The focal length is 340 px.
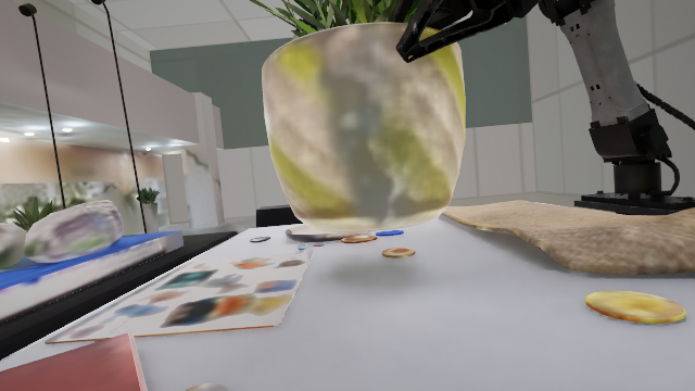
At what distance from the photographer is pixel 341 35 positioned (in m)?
0.228

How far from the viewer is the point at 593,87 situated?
1.832 feet

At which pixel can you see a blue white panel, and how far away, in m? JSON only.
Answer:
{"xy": [88, 247], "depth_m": 0.533}

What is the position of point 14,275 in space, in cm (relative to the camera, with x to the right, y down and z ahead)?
(-42.7, 10.2, 43.2)

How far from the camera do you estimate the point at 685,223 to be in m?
0.259

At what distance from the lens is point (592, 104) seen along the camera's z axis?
1.888ft

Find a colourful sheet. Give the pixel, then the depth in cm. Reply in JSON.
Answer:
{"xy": [228, 293], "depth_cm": 28.6}

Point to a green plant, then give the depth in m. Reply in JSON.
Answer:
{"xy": [351, 112], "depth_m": 0.229}

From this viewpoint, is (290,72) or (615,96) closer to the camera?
(290,72)

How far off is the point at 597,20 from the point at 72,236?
86.7 centimetres

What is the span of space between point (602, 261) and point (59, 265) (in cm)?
63.8

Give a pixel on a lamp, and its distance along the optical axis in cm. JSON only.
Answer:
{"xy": [27, 10], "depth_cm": 77.8}

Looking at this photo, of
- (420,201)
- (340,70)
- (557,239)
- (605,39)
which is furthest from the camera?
(605,39)

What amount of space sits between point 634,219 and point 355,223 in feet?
0.953

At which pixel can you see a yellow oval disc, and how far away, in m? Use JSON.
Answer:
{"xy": [633, 303], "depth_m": 0.197}

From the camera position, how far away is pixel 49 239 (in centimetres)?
48.5

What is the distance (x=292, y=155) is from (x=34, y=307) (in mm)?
395

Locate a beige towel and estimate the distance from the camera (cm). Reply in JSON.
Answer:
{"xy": [628, 249], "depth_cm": 25.4}

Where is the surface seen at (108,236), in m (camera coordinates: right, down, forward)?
(-0.407, 0.069, 0.572)

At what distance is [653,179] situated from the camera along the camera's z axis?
1.817 ft

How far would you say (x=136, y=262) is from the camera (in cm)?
59.3

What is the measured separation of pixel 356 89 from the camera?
0.227 metres
